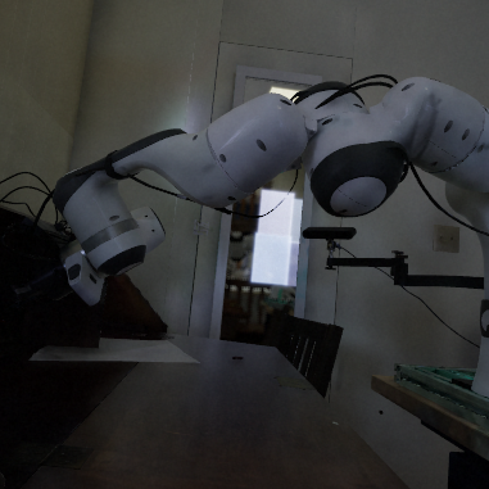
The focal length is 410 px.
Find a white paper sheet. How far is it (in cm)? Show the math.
Position in the image: (122, 352)
Edges: (41, 348), (182, 350)
Apparent size = √((182 − 41)² + (350 − 348)²) = 141 px
Actual size ≈ 28.8 cm
Depth = focal length × actual size ÷ apparent size = 410 × 28.8 ÷ 141 = 83.7 cm
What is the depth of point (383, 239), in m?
1.779
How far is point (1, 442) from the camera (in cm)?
37.2
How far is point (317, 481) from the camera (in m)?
0.376
